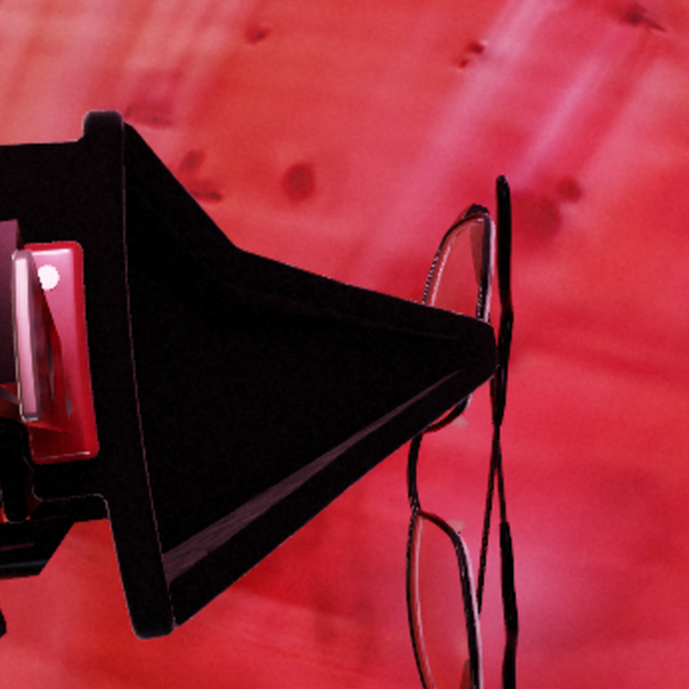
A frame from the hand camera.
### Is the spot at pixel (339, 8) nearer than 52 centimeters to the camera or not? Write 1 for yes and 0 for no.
1

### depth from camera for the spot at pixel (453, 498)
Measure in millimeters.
271 millimeters

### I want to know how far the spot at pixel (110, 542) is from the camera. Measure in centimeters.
26.3 centimeters

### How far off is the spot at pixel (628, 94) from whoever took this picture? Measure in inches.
15.1 inches

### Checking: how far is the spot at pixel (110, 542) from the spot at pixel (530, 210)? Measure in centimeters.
26.8 centimeters

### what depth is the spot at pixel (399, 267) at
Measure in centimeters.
32.0 centimeters

